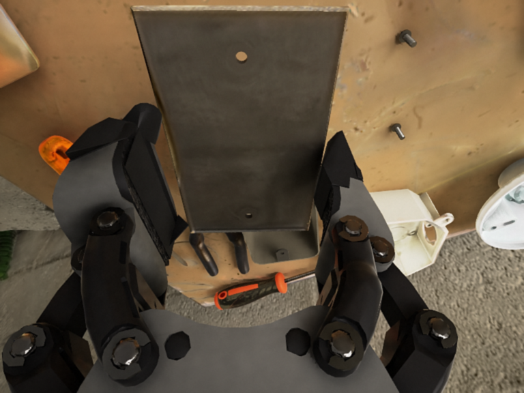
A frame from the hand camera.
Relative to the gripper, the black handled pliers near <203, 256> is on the left.
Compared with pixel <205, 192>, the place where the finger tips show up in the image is higher.
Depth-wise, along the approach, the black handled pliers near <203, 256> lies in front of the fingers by 4 centimetres.
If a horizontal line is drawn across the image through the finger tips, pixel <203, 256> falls below it.
